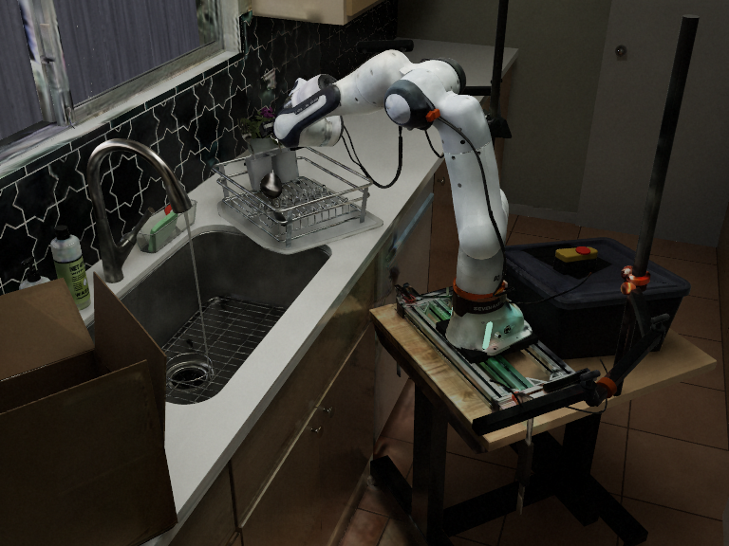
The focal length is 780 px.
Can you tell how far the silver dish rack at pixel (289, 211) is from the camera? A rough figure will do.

201 centimetres

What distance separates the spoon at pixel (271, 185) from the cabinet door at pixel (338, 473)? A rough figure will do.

86 centimetres

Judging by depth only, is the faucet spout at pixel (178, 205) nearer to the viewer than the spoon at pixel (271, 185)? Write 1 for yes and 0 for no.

1

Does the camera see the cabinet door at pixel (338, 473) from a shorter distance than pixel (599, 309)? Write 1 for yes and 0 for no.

0

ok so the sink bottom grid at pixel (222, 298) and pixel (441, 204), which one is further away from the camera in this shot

Pixel (441, 204)

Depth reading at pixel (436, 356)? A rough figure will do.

201 centimetres

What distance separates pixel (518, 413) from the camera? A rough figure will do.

129 centimetres

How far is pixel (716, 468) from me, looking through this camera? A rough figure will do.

265 centimetres

